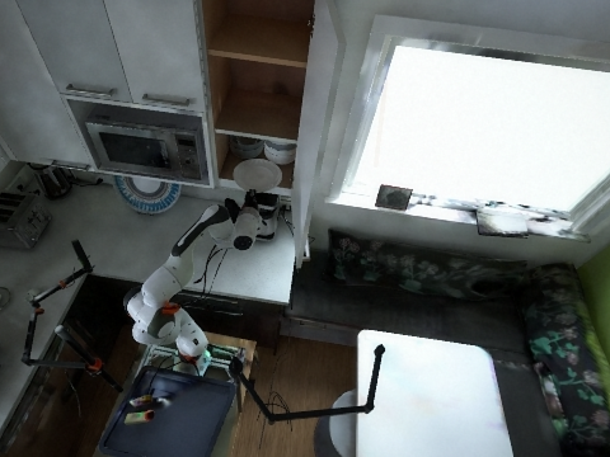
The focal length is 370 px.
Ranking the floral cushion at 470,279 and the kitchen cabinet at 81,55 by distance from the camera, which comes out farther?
floral cushion

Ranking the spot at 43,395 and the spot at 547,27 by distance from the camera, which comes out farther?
spot at 43,395

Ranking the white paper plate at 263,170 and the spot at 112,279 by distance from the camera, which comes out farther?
spot at 112,279

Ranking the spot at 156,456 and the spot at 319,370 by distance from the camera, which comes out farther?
spot at 319,370

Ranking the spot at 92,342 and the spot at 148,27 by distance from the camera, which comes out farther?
spot at 92,342

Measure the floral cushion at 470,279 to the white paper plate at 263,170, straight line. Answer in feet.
5.0

